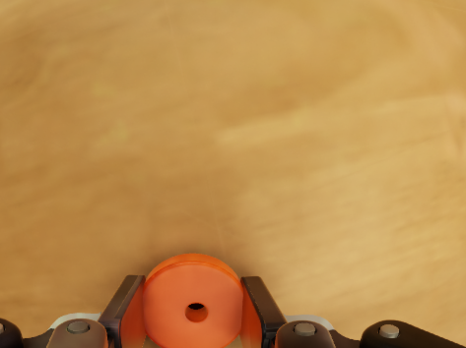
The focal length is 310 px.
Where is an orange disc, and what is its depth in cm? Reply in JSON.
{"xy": [217, 285], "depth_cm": 9.4}
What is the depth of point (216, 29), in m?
0.098
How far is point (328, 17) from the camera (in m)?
0.097
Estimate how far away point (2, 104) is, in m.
0.100
